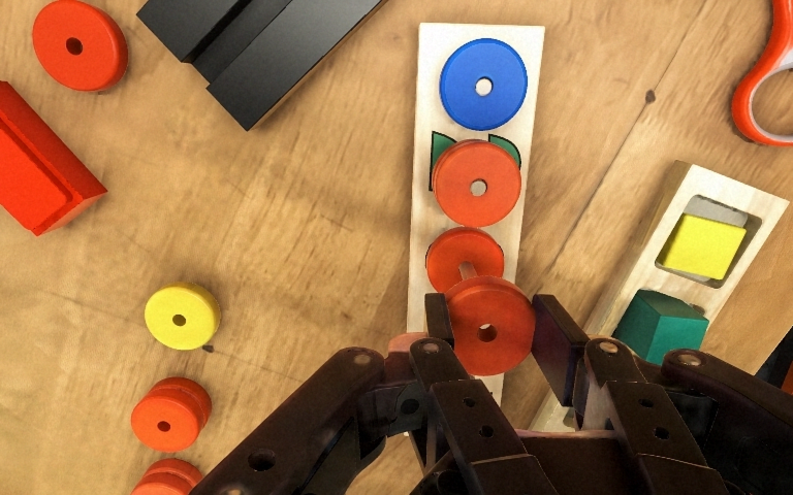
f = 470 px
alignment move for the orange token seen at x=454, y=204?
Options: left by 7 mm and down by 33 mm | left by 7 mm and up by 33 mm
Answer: left by 7 mm and up by 33 mm
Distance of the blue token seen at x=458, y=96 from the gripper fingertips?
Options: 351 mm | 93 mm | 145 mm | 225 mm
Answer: 93 mm
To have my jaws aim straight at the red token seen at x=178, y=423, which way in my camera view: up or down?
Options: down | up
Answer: down
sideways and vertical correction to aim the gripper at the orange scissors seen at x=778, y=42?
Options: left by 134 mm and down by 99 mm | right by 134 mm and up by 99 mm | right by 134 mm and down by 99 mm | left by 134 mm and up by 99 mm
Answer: right by 134 mm and up by 99 mm
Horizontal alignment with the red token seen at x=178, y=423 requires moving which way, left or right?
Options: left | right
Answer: left
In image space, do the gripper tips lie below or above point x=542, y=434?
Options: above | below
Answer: above
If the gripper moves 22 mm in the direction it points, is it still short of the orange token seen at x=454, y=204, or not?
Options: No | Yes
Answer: Yes
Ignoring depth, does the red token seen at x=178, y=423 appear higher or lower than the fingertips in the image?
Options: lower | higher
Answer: lower
